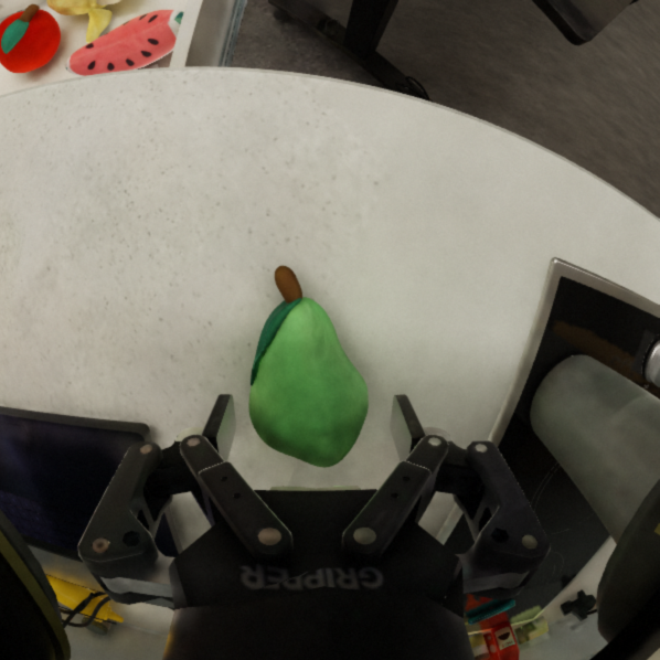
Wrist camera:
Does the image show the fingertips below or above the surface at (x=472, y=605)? Above
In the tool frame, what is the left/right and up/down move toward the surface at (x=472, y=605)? Right by 20.3 cm; down by 32.1 cm
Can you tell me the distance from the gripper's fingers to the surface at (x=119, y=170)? 17.1 cm
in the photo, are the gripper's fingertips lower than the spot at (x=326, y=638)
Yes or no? No
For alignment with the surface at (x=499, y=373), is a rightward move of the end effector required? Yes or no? Yes
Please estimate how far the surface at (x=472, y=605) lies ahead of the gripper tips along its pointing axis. 1.9 cm
